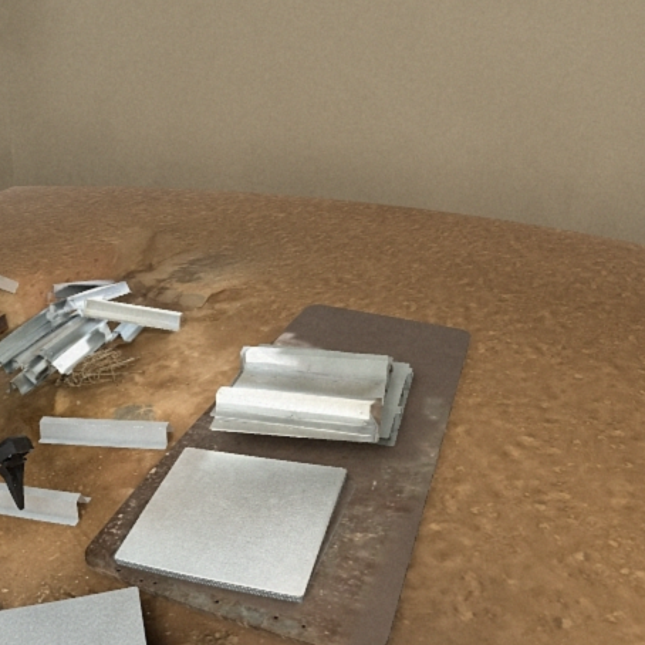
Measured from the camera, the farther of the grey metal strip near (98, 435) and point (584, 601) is the grey metal strip near (98, 435).
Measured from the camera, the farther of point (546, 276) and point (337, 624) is point (546, 276).
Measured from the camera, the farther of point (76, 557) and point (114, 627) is point (76, 557).
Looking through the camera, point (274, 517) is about 959 mm away.
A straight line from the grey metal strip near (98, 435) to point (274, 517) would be 474 mm long.
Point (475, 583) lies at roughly 837 mm from the camera.
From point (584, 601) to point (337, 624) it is 384 mm.
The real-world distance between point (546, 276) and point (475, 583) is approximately 1522 mm.
